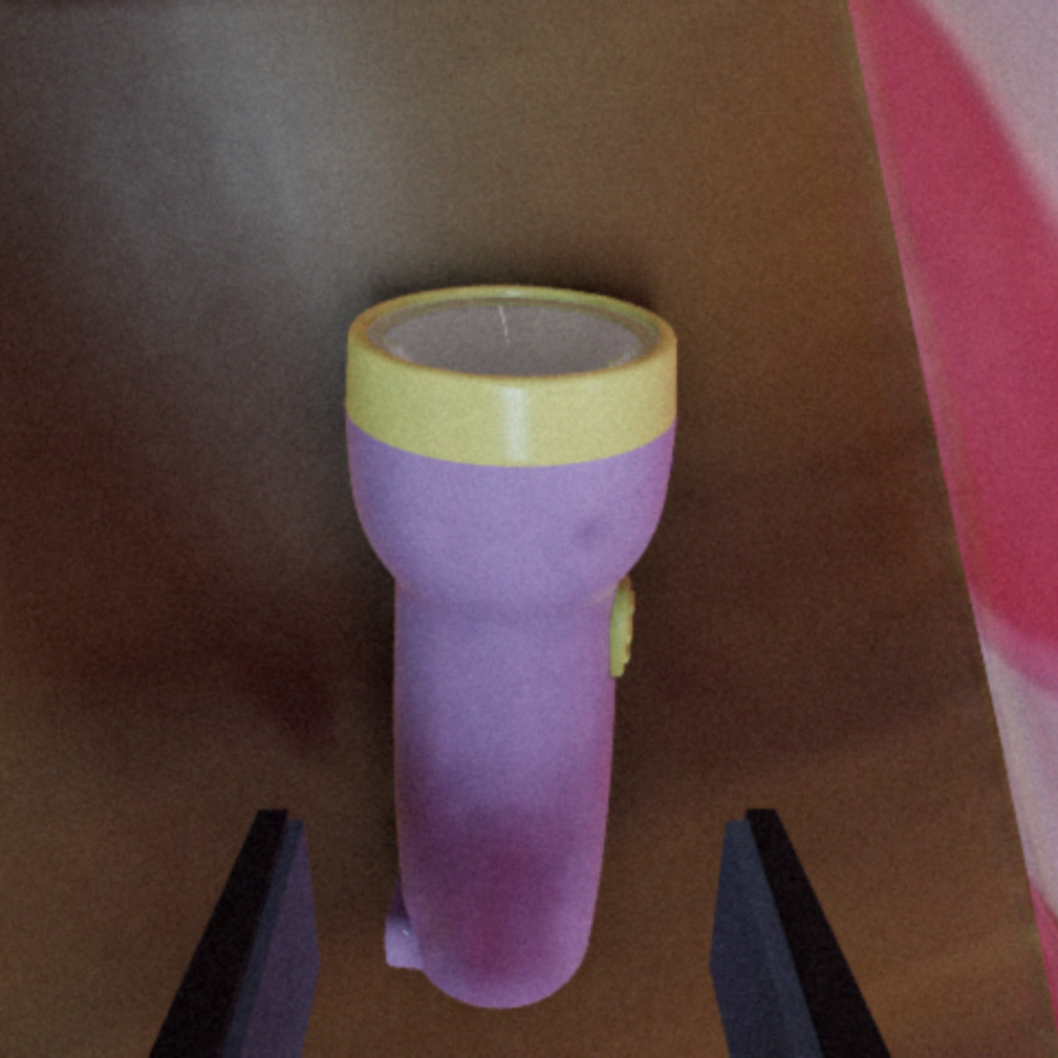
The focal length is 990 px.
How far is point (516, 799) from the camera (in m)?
0.147
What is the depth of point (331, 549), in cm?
16.8
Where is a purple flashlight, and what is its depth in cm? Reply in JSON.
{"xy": [505, 580], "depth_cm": 12.5}
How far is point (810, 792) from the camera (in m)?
0.209
